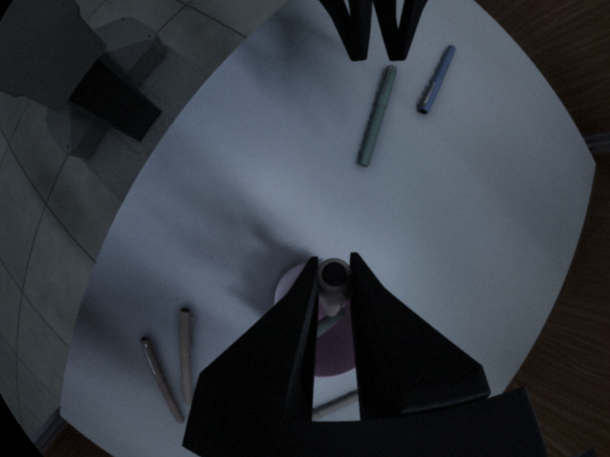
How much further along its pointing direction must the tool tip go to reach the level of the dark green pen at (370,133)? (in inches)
8.0 in.

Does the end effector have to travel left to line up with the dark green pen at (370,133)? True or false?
false

